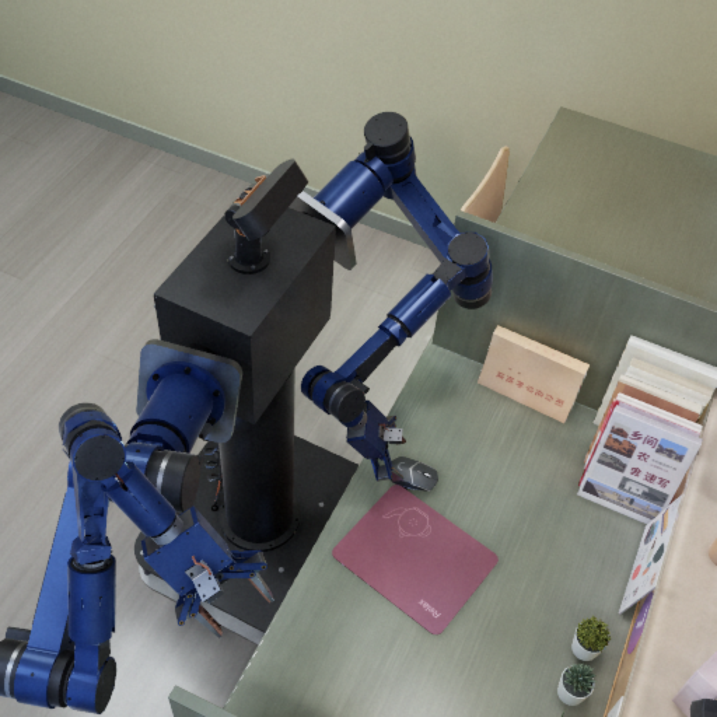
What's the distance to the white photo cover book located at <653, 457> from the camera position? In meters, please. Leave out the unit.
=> 1.79
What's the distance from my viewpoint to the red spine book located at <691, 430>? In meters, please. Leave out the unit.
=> 1.74
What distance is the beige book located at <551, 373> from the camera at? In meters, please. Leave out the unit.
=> 1.99
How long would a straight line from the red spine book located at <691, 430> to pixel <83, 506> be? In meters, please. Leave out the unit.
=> 1.12
